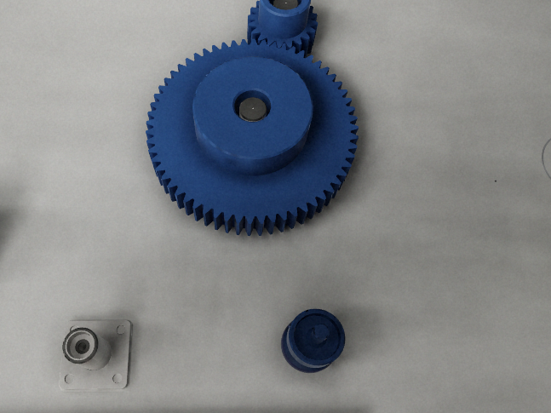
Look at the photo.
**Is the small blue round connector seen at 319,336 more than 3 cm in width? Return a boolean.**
false

